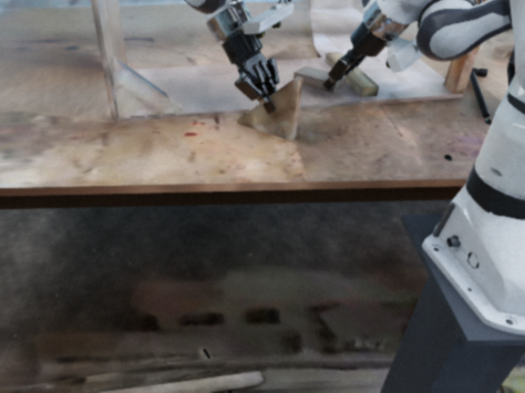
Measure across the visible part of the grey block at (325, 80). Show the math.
Actual size ≈ 12.9 cm
Endpoints: (293, 72), (344, 85)
Apparent size = sqrt((344 - 293)^2 + (85 - 72)^2) = 53 px
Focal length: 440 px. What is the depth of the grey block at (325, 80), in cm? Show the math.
Distance from the camera = focal length * actual size / apparent size = 440 * 12.9 / 53 = 107.1 cm
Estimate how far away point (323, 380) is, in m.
1.41
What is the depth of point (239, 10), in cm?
86.5
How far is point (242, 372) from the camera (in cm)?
143.3
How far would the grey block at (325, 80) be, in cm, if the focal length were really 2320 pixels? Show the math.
Distance from the camera = focal length * actual size / apparent size = 2320 * 12.9 / 53 = 564.7 cm
